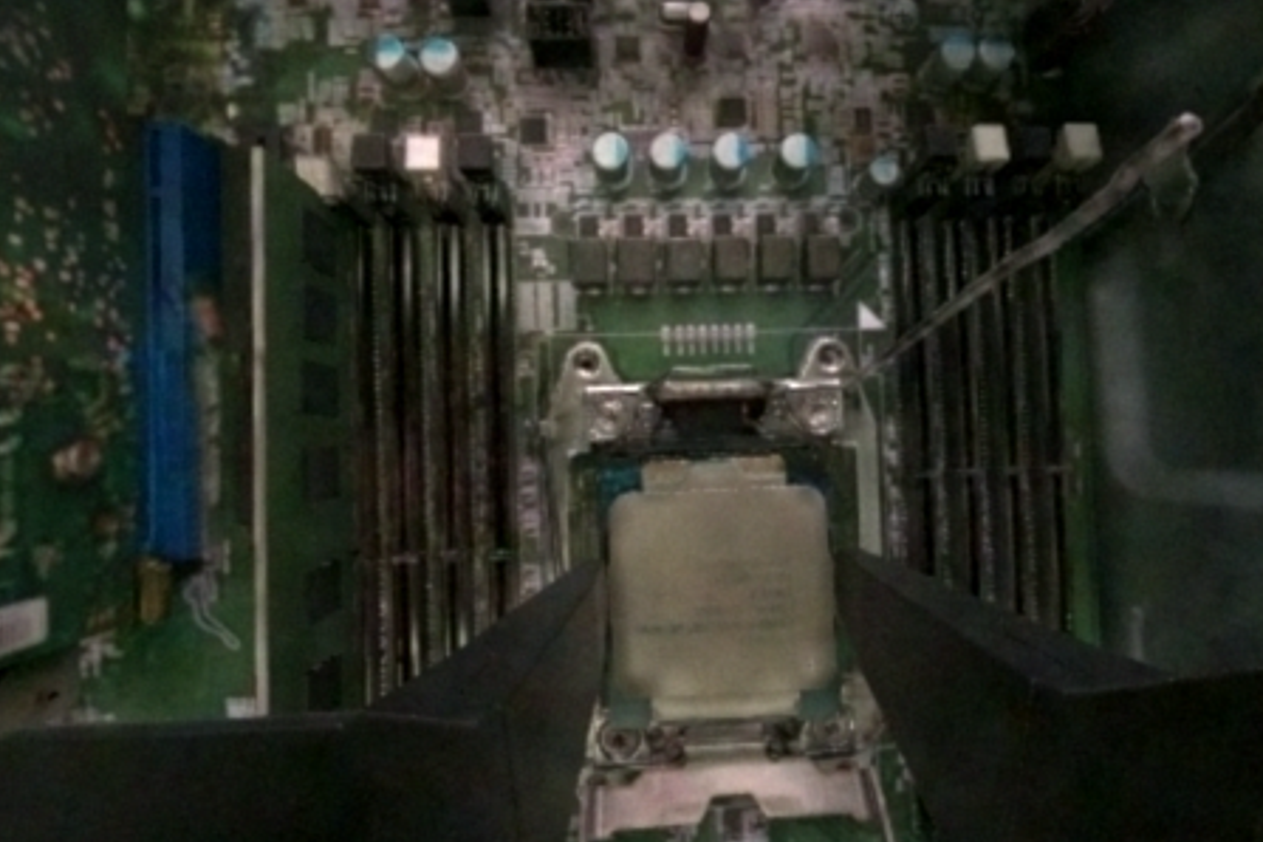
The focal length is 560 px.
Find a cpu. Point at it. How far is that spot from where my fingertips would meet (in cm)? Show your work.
Where the fingertips would meet: at (715, 582), depth: about 11.0 cm
Cpu: at (767, 642), depth: about 10.6 cm
Ahead = object depth - fingertip depth = 10.6 - 11.0 = -0.4 cm
Right of the fingertips: about 1.0 cm
Down from the fingertips: about 1.1 cm
Distance = sqrt(ahead^2 + right^2 + down^2) = sqrt((-0.4)^2 + 1.0^2 + 1.1^2) = 1.5 cm
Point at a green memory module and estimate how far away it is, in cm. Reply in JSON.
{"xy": [289, 309], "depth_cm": 9.8}
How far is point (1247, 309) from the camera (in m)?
0.105
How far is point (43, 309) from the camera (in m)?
0.094
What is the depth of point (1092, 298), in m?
0.134
